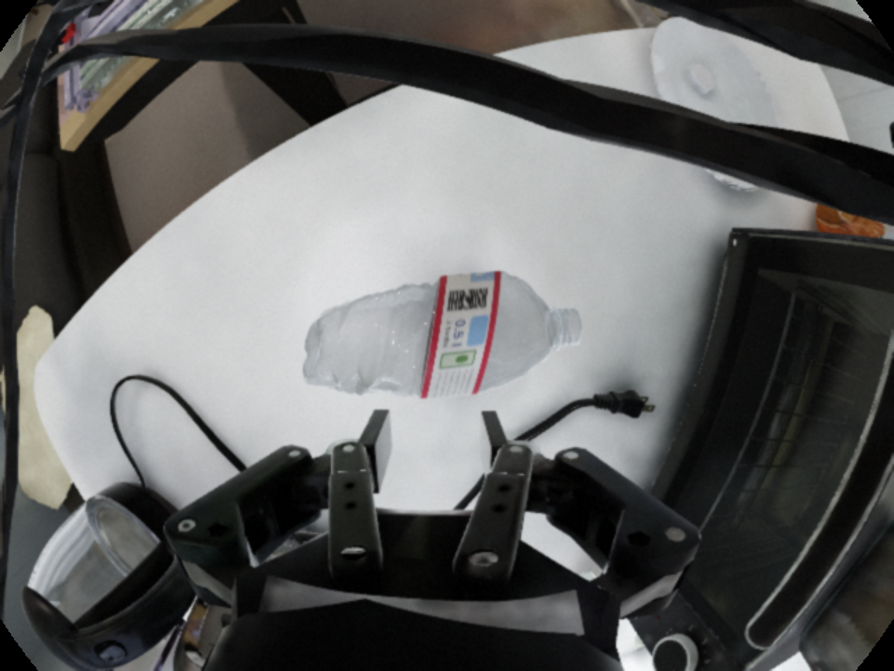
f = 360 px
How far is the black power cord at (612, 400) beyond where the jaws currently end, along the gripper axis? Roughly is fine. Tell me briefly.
Looks like 4 inches.
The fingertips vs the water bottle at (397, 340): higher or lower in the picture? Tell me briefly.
In the picture, the fingertips appear lower than the water bottle at (397, 340).
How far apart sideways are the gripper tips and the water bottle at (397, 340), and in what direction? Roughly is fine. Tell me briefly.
Something like 1 inch left.
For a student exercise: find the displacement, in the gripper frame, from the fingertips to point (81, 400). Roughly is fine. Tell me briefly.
About 16 inches left, 2 inches down and 4 inches forward.
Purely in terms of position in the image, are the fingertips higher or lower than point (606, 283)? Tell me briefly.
The fingertips are lower in the image.
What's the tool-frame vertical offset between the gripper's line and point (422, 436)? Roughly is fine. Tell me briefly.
Shift 2 inches down to line up.
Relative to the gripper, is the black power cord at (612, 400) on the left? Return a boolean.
False
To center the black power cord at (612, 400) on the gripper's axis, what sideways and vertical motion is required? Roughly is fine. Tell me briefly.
It's 5 inches right and 1 inch down.
